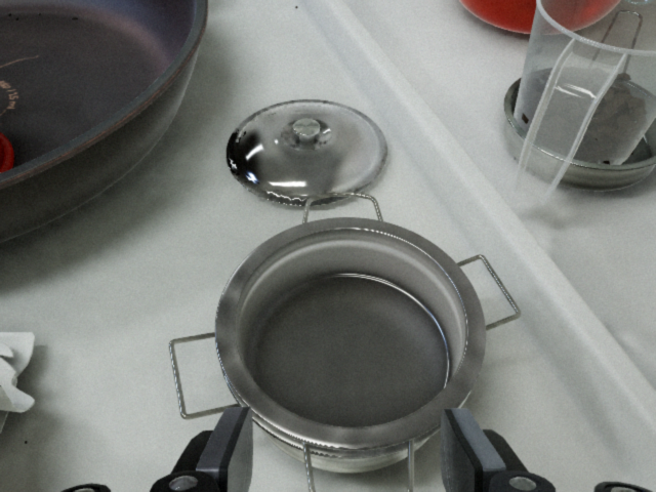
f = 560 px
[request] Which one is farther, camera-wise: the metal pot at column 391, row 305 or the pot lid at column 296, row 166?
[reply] the pot lid
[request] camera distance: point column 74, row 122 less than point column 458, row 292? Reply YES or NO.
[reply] NO
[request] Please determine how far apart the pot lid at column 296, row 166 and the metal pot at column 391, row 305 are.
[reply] 4.0 inches
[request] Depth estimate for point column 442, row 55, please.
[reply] 15.9 inches
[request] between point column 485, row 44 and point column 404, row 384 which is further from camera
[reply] point column 485, row 44
